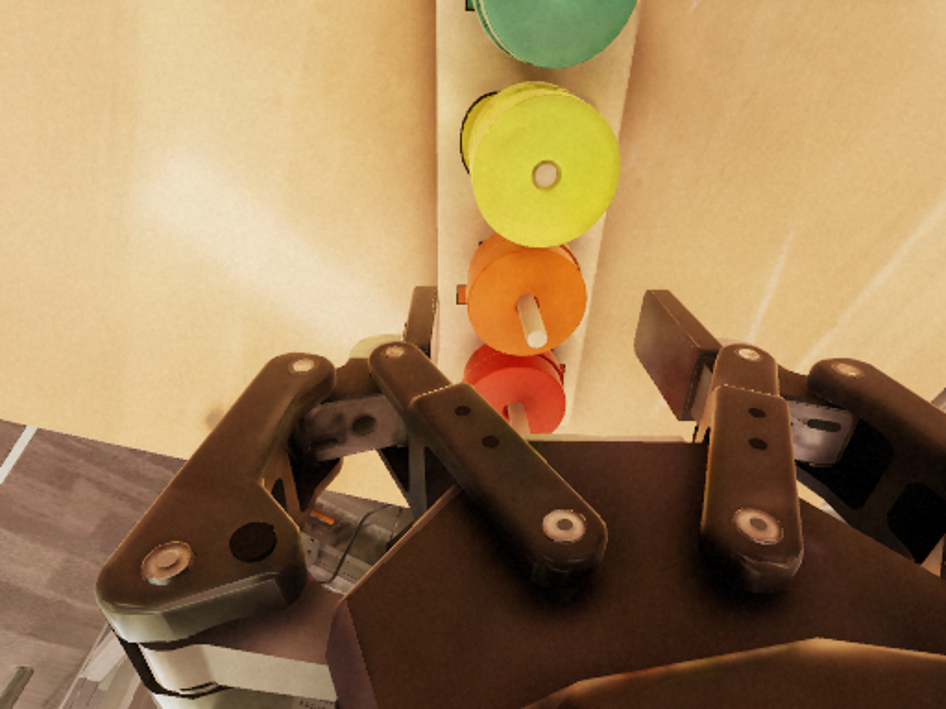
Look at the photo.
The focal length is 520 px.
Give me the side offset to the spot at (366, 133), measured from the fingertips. 5.1 centimetres to the left
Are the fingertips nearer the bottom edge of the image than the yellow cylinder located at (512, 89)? Yes
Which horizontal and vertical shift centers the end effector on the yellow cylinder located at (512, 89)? 0.9 centimetres to the left, 6.1 centimetres up
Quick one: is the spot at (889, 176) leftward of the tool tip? No
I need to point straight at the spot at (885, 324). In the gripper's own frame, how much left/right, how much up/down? 14.8 centimetres to the right, 2.5 centimetres down
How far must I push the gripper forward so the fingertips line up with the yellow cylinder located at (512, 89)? 0.7 centimetres
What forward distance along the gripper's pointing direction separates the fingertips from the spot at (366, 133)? 2.6 centimetres
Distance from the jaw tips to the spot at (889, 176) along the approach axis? 3.0 centimetres
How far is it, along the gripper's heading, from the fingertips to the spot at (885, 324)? 3.2 centimetres
